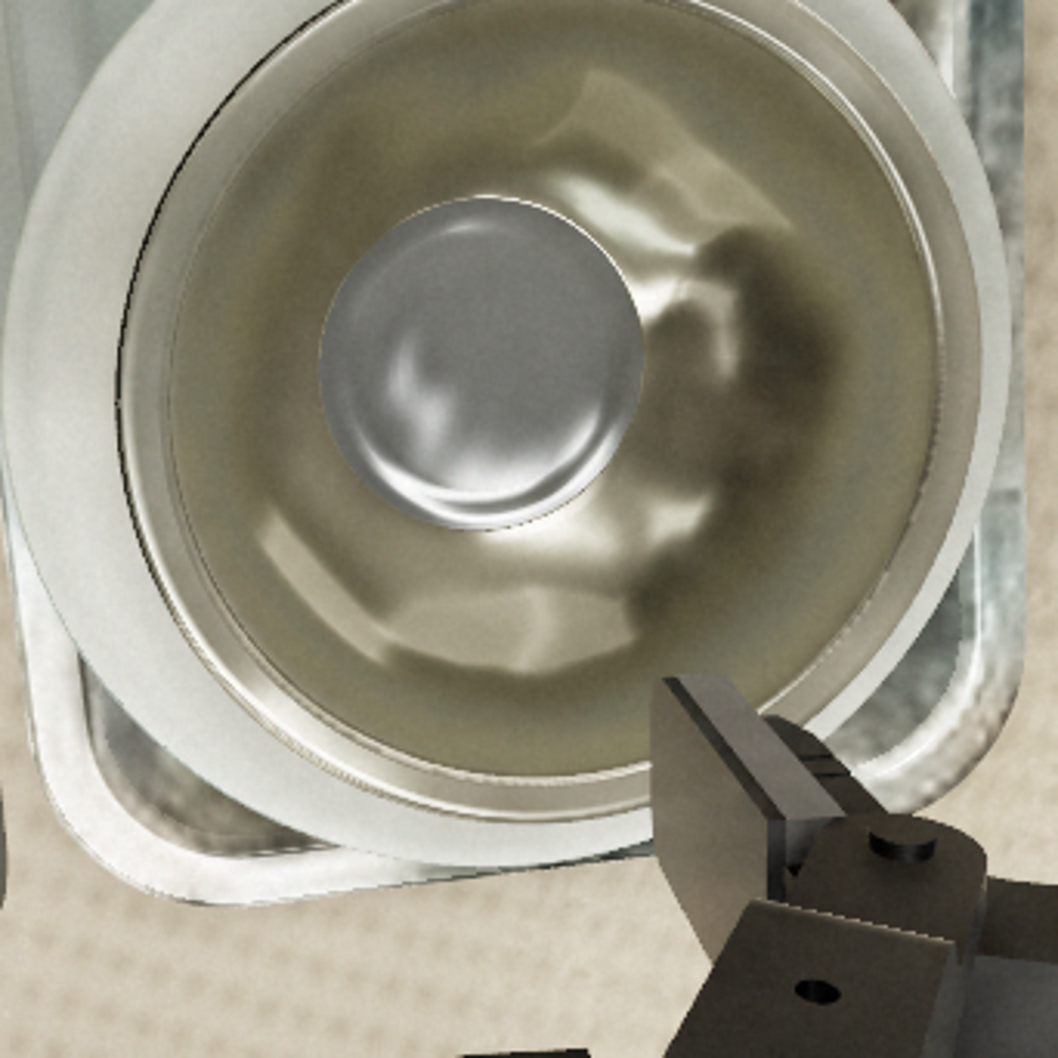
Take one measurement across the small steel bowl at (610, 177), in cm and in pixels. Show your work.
Real size ≈ 13.5 cm
Edges: (152, 579), (939, 169)
Size in the image = √((939 - 152)² + (579 - 169)²) = 887 px
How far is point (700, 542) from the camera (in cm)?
26.1
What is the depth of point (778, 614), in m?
0.243
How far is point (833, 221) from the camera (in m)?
0.236
